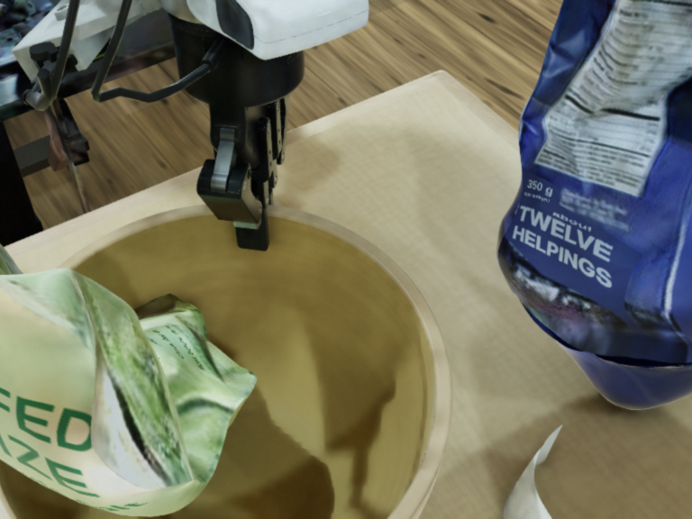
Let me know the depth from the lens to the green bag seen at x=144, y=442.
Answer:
405 millimeters
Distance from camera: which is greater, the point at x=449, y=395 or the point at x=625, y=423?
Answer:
The point at x=625, y=423
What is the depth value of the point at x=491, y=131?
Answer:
889 millimeters
